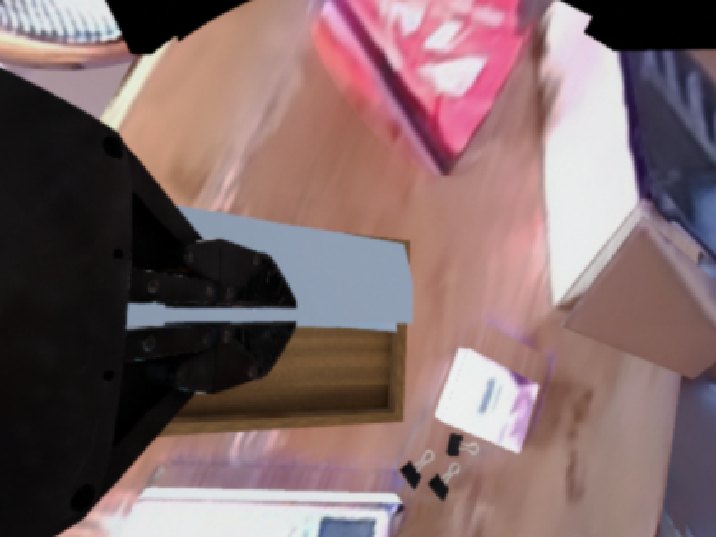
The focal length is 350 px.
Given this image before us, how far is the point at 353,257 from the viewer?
224 mm

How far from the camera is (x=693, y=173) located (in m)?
0.358

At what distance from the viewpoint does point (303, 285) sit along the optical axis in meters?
0.208

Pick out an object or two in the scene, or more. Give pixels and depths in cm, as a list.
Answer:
- small white box (494, 401): 32.5 cm
- wooden tray (283, 419): 27.3 cm

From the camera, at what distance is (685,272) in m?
0.358

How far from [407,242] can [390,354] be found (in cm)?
10.4

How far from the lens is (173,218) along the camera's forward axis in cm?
12.0

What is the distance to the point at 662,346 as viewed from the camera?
341mm

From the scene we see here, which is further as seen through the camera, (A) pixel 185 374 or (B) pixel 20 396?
(A) pixel 185 374

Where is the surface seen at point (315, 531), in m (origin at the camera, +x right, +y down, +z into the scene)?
(-0.031, 0.209, 0.274)

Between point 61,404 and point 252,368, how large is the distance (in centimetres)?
8.7

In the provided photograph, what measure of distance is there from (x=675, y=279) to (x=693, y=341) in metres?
0.072

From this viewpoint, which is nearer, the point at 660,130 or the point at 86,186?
the point at 86,186

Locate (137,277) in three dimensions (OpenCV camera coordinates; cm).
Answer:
(-5.5, 0.3, 9.7)

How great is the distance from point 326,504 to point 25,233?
0.293m

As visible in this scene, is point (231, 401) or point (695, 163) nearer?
point (231, 401)

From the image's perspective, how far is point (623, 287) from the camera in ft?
1.215

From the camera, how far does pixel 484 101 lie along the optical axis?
381 mm
